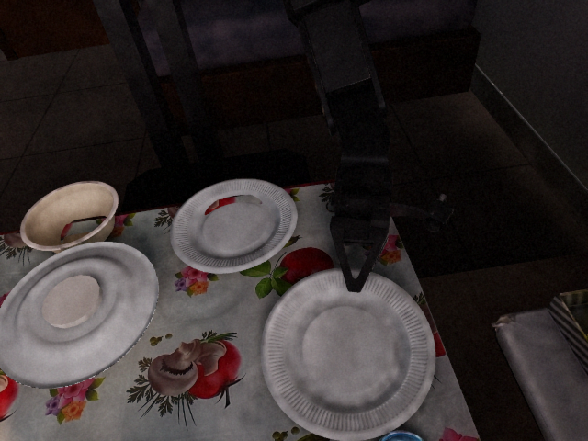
Q: I'm wondering how far the plate at pixel (375,370) is from the point at (479,76).
A: 187.3 centimeters
Q: Depth check: is the plate at pixel (375,370) in front of the beige bowl at pixel (88,198) from the camera's point of view? Yes or no?
A: Yes
Q: is the point at (479,76) more distant from the lens than the point at (468,270)
Yes or no?
A: Yes
Q: From where this photo was taken, how far away is the point at (199,296)?
A: 54.0 centimeters
Q: What's the camera's distance to the point at (367,281)?
A: 49.0 centimeters
Q: Which is the more faraway one, the point at (312,359) or the point at (197,286)?
A: The point at (197,286)
